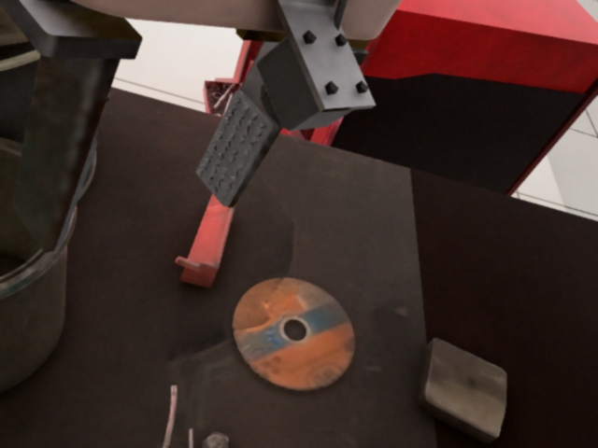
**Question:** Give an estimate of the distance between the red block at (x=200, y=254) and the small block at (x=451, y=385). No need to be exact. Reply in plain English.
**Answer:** My estimate is 20cm.

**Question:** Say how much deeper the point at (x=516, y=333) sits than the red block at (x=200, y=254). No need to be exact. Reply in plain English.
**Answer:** Looks like 7cm.

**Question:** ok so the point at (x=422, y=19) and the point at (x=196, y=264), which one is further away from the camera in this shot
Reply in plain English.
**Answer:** The point at (x=422, y=19) lies farther out.

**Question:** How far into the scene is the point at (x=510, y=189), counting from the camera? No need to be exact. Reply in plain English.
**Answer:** It's roughly 104cm from the lens.

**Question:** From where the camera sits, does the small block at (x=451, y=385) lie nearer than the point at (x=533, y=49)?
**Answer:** Yep

